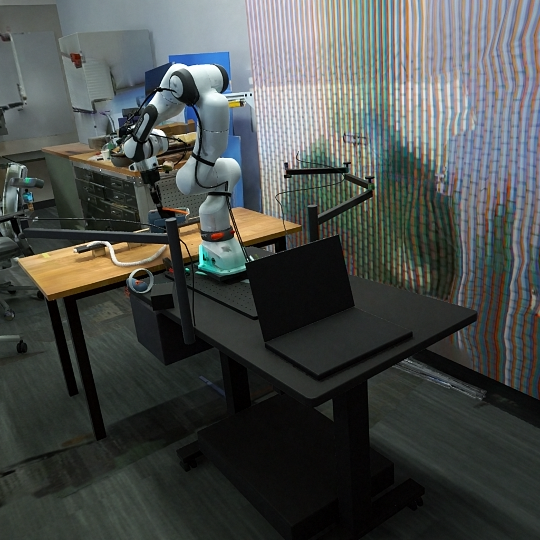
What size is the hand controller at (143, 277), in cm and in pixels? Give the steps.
Real span ~ 9.3 cm
Edges: (132, 289), (150, 271)
Apparent span = sqrt((150 - 132)**2 + (289 - 271)**2) = 25 px
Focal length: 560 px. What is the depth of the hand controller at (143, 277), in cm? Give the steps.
Depth = focal length * real span / apparent span = 560 * 9.3 / 25 = 208.3 cm
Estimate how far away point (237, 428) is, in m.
2.154
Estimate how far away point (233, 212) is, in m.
3.070
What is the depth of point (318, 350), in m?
1.485
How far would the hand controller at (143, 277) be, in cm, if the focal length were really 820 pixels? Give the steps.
Depth = focal length * real span / apparent span = 820 * 9.3 / 25 = 305.0 cm
